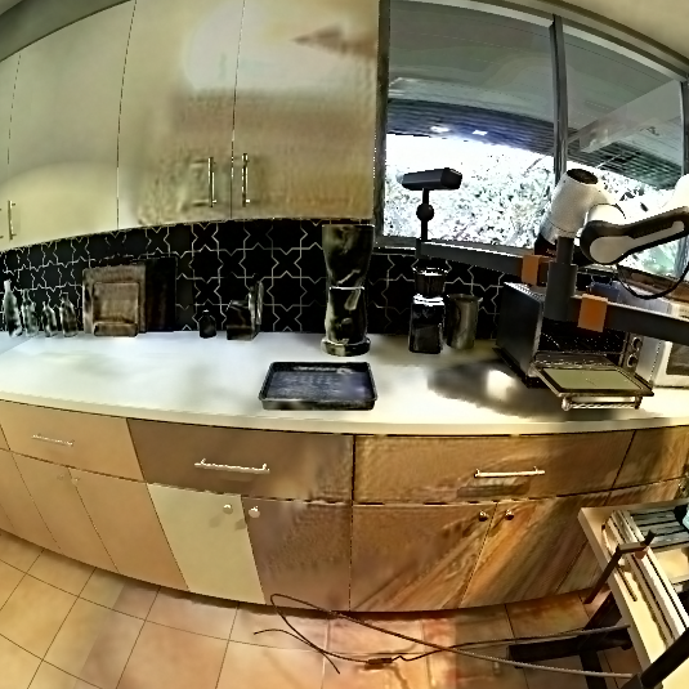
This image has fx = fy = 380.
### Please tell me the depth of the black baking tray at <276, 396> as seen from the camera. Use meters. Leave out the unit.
0.938

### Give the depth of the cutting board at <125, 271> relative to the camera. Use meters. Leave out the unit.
1.350

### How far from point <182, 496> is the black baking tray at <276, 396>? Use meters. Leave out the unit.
0.417

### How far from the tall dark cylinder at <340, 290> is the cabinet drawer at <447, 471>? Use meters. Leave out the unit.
0.624

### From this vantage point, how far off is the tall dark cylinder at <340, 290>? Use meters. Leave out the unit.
1.166

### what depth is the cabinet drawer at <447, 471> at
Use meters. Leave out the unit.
0.874

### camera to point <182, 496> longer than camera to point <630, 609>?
Yes

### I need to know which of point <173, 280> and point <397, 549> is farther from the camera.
point <173, 280>

